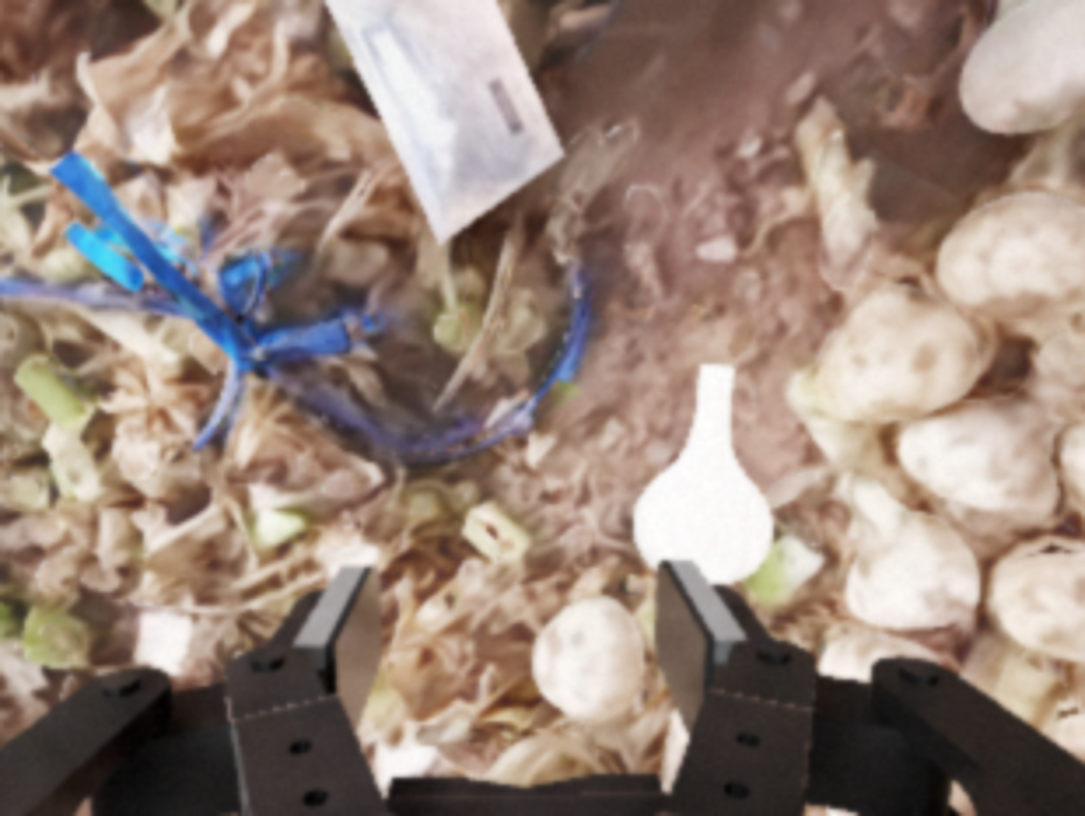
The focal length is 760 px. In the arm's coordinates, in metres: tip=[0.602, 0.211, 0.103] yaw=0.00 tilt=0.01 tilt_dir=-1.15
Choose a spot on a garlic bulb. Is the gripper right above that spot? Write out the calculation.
Garlic bulb: pixel (600, 660)
Where the gripper would land: (512, 448)
Offset right in the image ≈ 0.029 m
Offset up in the image ≈ -0.062 m
Image right, in the arm's axes = (cos(yaw), sin(yaw)) = (cos(0.00), sin(0.00)) = (1.000, 0.000)
Image up, in the arm's axes = (-sin(yaw), cos(yaw)) = (0.000, 1.000)
Move = offset right × image right + offset up × image up = 0.029 × (1.000, 0.000) + (-0.062) × (0.000, 1.000) = (0.029, -0.062) m
New position = tip + move = (0.602, 0.211) + (0.029, -0.062) = (0.631, 0.149) m
Distance to move = √(0.029² + (-0.062)²) = 0.068 m
Lined up (within 0.02 m)? 0.068 ≥ 0.02, so no
